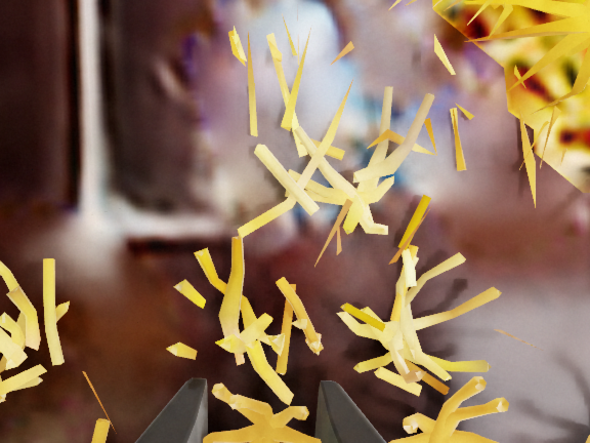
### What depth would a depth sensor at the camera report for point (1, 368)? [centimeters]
11.4 centimeters

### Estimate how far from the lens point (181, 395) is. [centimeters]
10.0 centimeters

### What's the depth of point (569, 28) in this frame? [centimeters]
10.6 centimeters

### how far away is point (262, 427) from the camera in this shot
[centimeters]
11.3 centimeters

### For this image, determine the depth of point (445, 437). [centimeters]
11.2 centimeters

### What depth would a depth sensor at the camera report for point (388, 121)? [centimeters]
11.4 centimeters

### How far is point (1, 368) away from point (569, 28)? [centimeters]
11.2 centimeters

